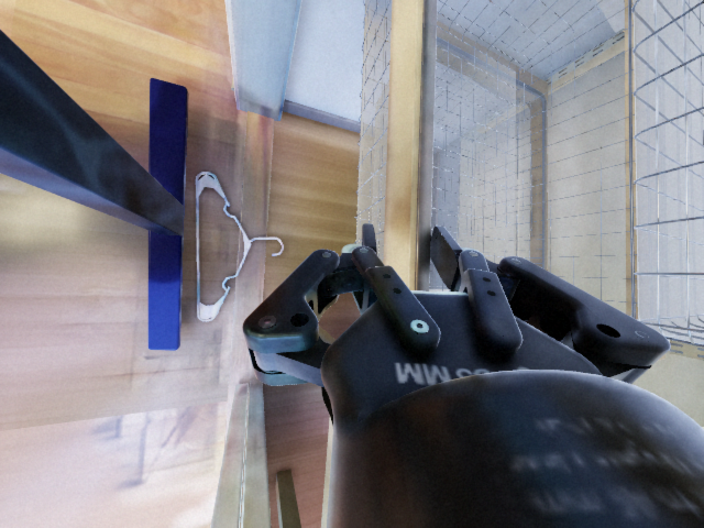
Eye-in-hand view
viewer distance to the white hanger at pixel x=207, y=312: 69.3 cm
point x=440, y=325 camera range: 8.1 cm
less depth (point x=254, y=240 vs point x=273, y=28): point x=273, y=28
point x=386, y=30-to-point x=250, y=405 depth gap: 32.9 cm
point x=361, y=212 distance to camera: 30.5 cm
the white hanger at pixel x=207, y=312 ↔ point x=250, y=405 distance: 28.7 cm
point x=254, y=240 to point x=386, y=30 straight line: 62.1 cm
camera depth of point x=425, y=9: 16.3 cm
